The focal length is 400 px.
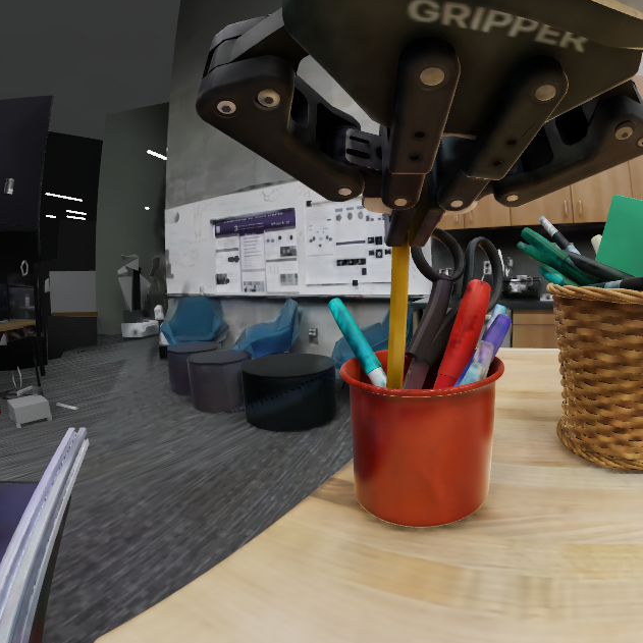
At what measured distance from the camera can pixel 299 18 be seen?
0.187ft

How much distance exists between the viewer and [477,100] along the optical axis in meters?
0.075

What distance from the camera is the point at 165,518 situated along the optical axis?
1.629m

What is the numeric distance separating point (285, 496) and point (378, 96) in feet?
6.664

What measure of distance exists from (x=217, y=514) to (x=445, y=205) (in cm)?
192.6

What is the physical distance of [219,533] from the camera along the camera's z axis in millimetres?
1549

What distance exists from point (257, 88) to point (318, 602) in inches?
7.12

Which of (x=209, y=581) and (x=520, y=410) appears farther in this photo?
(x=520, y=410)

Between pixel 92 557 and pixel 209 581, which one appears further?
pixel 92 557

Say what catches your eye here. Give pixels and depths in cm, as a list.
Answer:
- yellow pencil (391, 382): 18.4 cm
- red cup (421, 447): 17.5 cm
- dark green marker (560, 256): 25.2 cm
- black scissors (429, 336): 23.2 cm

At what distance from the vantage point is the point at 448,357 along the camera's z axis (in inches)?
8.51

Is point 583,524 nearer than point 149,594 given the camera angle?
Yes

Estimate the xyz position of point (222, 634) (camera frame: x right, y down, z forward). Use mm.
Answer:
(-39, 124, 119)

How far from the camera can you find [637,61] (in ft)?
0.174

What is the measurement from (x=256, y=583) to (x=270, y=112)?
0.181 meters

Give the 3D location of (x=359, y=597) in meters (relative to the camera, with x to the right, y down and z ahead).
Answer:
(0.015, 0.118, 0.140)

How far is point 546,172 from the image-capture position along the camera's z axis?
0.327 feet

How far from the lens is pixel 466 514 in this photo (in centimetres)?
18.2
